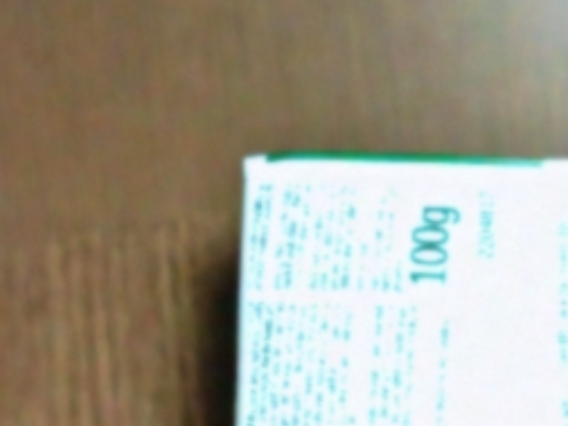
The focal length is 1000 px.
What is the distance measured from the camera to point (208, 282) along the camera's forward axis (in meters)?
0.16

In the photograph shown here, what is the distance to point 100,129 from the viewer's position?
17.1 centimetres

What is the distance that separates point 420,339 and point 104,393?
5.8 centimetres

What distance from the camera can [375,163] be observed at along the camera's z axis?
0.437ft

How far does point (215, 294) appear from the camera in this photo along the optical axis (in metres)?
0.16

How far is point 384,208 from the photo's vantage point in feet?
0.43

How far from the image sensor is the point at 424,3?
16.6 centimetres

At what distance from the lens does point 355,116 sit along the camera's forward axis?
16.4 cm

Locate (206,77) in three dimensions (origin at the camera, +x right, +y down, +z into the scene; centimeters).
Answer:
(-1.2, -2.1, 17.0)

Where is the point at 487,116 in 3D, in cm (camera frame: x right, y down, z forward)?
(3.3, -1.6, 16.0)

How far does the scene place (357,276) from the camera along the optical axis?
129 millimetres

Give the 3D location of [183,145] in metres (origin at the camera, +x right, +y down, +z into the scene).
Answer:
(-0.015, -0.010, 0.168)

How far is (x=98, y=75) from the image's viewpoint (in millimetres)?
173
